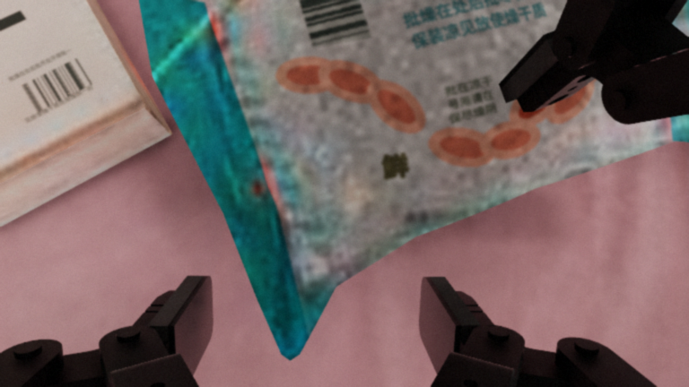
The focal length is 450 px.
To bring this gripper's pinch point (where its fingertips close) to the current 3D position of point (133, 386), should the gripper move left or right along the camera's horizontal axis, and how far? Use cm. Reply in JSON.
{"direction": "left", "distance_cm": 2.7}

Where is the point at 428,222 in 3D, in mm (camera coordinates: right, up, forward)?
(29, -10, 157)

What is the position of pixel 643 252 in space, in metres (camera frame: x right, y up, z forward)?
(0.167, -0.033, 0.251)

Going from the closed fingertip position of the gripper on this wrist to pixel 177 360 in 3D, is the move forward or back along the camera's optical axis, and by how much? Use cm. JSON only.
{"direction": "back", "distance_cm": 6.6}

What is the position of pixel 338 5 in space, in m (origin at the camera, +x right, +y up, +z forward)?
(-0.002, 0.066, 0.159)

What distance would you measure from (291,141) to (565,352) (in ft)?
0.340

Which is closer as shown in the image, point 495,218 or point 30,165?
point 30,165

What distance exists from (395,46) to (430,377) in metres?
0.167

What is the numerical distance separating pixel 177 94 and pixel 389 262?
0.453 ft

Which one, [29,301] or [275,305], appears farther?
[29,301]

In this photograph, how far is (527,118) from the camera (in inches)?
5.95

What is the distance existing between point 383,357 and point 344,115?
5.46 inches

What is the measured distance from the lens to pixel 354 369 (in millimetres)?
231

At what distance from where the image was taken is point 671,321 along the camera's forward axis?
9.56 inches

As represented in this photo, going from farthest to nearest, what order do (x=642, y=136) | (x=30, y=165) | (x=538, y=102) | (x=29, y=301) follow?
(x=29, y=301) > (x=30, y=165) > (x=642, y=136) > (x=538, y=102)

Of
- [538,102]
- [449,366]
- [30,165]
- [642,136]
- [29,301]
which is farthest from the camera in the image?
[29,301]

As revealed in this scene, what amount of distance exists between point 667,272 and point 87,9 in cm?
33.8

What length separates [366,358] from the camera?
23.2 centimetres

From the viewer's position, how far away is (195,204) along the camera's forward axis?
0.247 metres

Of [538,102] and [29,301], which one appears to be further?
[29,301]

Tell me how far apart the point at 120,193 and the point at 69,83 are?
0.201 ft

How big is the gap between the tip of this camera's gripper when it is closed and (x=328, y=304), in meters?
0.089

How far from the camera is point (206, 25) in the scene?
0.552 ft

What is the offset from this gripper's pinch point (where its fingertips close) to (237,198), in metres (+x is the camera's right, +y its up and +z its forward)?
(-0.029, 0.035, 0.007)

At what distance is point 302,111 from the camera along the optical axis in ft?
0.513

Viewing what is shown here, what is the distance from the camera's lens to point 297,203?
0.516 ft

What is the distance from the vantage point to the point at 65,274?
0.774 feet
